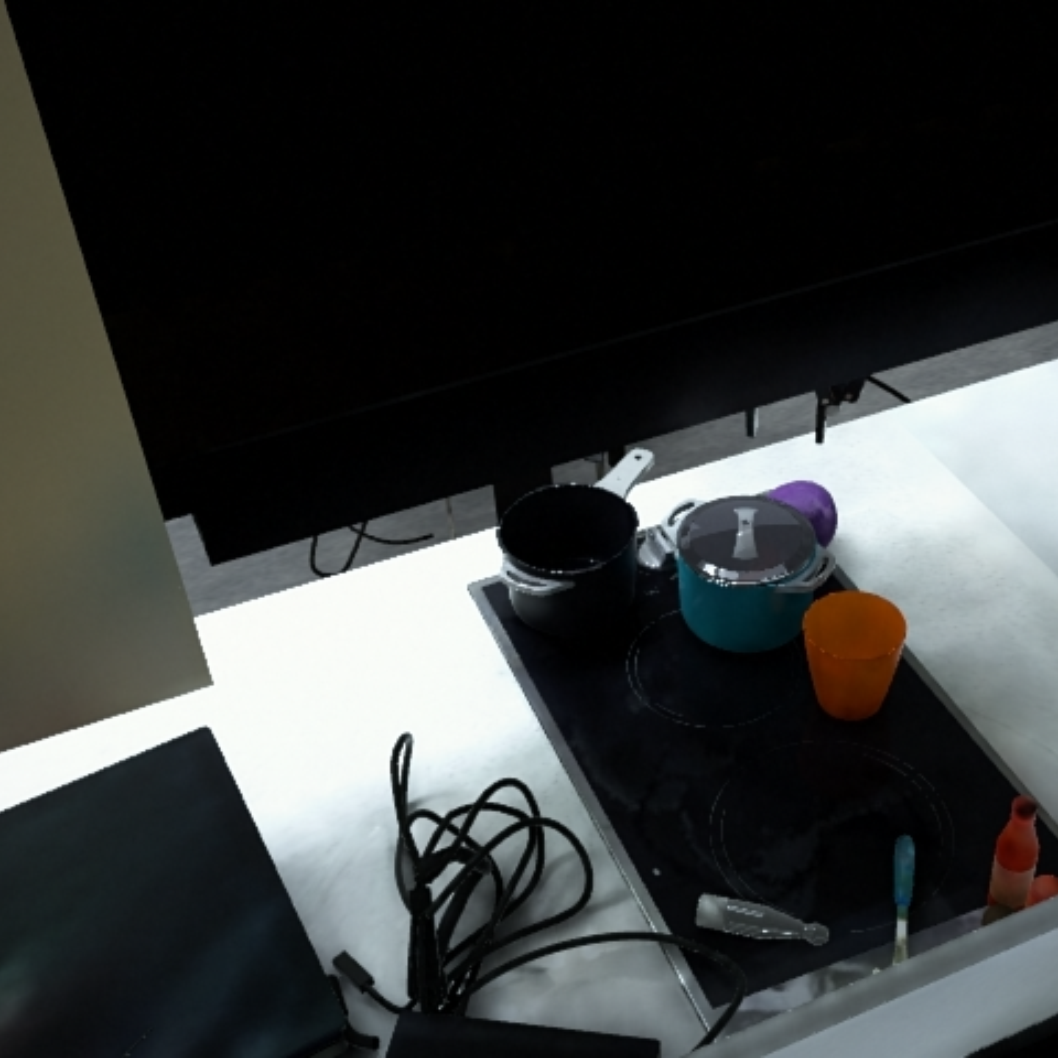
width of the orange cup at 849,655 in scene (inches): 3
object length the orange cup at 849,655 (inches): 4
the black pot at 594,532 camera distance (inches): 52
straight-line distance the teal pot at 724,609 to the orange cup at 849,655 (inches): 4
